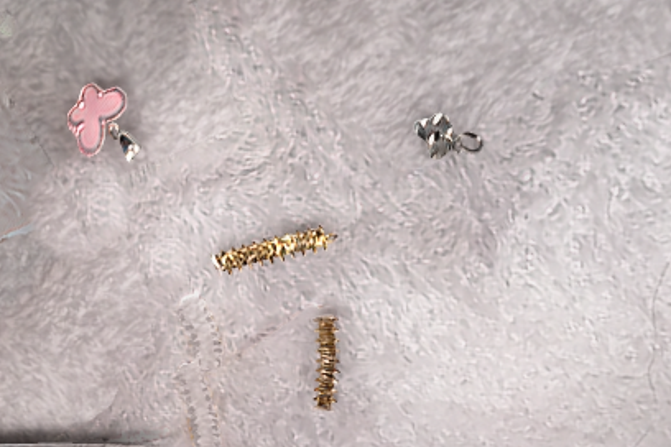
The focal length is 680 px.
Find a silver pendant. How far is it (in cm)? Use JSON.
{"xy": [438, 124], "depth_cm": 14.0}
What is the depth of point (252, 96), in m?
0.141
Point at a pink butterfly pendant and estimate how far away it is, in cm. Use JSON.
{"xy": [91, 96], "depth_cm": 13.9}
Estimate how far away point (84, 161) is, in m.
0.148
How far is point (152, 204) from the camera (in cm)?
15.1
